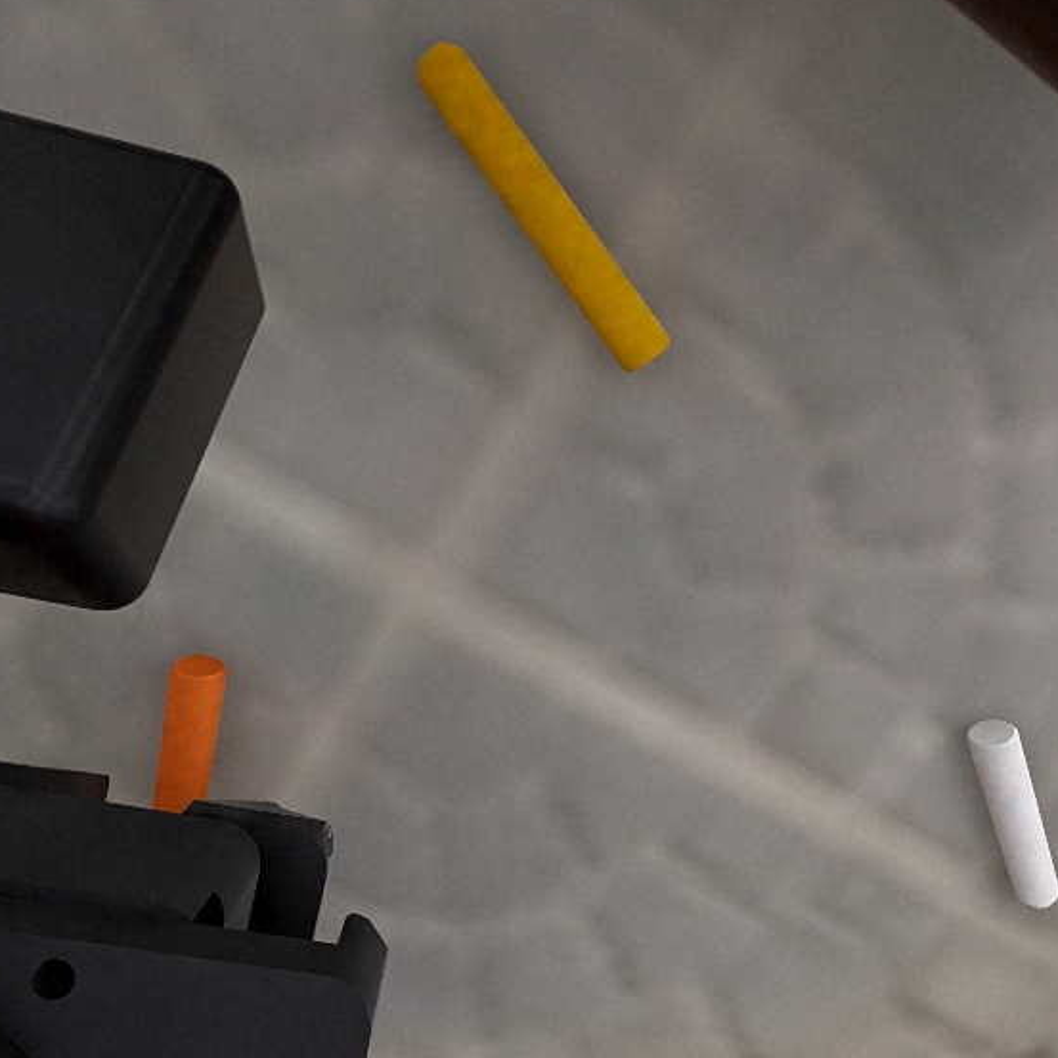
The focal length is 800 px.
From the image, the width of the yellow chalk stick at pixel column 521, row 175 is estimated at 0.4 in.
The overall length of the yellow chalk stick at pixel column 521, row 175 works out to 2.7 in.
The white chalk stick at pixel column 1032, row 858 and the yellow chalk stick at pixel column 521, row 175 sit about 7.6 in from each other.
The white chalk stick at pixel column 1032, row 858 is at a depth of 7.5 in.
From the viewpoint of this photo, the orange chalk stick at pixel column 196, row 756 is 6.8 in away.
